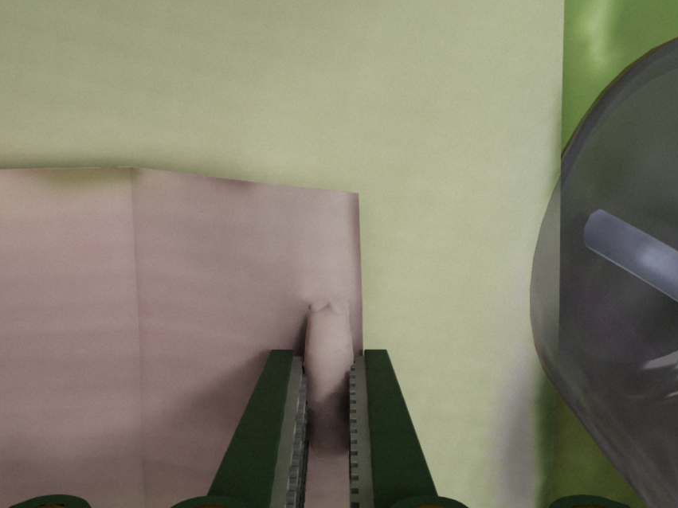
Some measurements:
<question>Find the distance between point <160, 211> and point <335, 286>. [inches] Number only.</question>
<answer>1.5</answer>
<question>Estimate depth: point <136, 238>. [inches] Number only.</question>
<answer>7.8</answer>
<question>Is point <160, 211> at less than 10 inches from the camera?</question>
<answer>yes</answer>
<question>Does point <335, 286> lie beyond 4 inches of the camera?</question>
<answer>yes</answer>
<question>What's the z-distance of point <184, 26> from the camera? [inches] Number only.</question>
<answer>7.6</answer>
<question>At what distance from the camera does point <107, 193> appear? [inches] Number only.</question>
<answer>7.6</answer>
